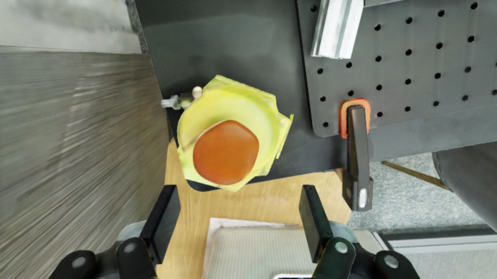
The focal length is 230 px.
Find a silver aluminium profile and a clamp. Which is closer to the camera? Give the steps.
Silver aluminium profile: pixel (342, 21), depth ≈ 18.0 cm
Clamp: pixel (354, 183), depth ≈ 21.3 cm
Depths: 18.0 < 21.3
Closer: silver aluminium profile
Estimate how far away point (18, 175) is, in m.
0.28
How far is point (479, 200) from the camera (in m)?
0.52
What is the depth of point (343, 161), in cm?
25.1
